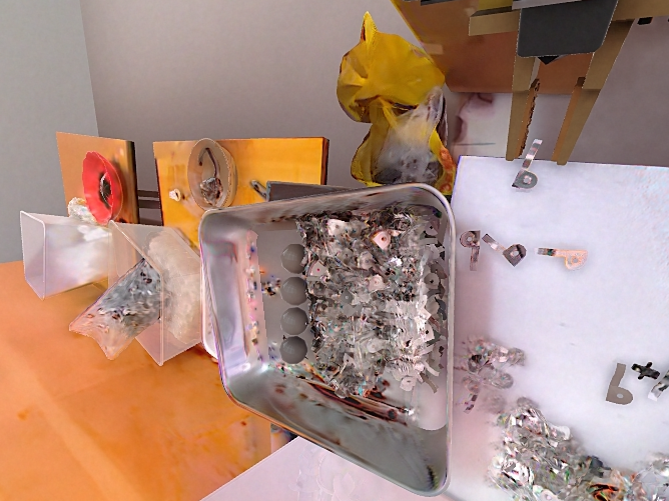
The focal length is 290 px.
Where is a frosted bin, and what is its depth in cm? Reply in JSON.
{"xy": [70, 244], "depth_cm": 94.1}
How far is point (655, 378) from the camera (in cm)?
15.0
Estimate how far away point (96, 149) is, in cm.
96.3
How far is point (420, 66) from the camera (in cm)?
71.8
